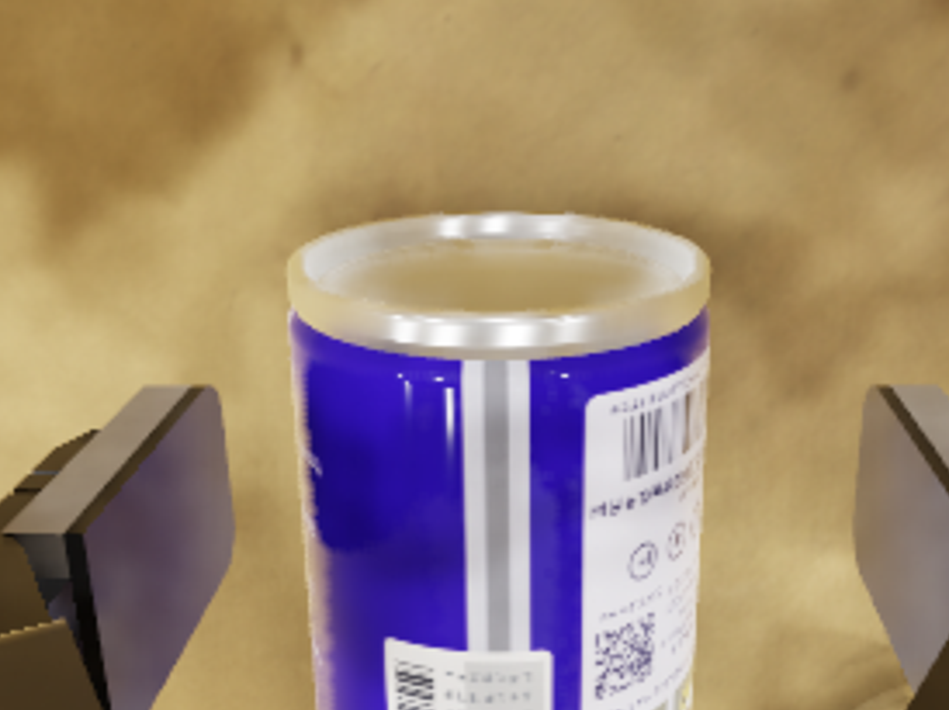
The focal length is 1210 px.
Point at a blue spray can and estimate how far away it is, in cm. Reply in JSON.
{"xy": [521, 355], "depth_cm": 11.0}
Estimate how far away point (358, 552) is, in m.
0.121
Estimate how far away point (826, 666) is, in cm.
17.3
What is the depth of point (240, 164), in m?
0.149
